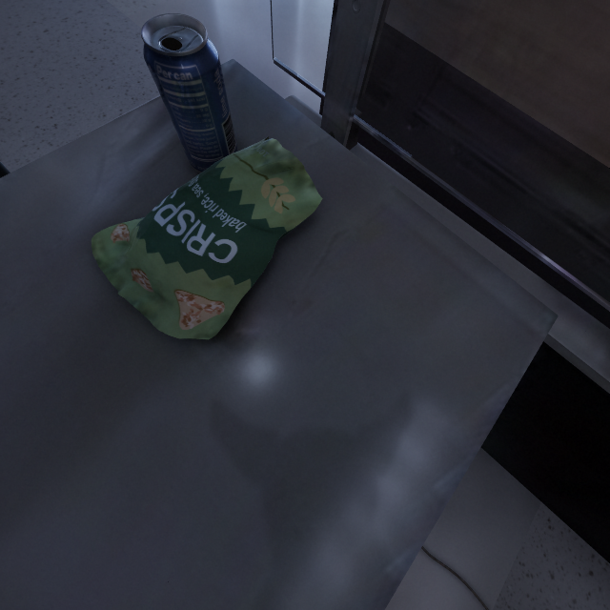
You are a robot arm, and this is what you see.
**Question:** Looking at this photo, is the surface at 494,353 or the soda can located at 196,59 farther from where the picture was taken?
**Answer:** the surface at 494,353

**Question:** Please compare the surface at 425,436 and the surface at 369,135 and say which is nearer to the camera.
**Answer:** the surface at 425,436

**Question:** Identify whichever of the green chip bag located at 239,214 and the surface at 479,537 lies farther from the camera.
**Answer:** the surface at 479,537

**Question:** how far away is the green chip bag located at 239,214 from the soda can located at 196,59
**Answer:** 13.0cm

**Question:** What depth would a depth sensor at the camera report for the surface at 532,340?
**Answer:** 27.4cm

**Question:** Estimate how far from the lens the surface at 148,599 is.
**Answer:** 18.3cm

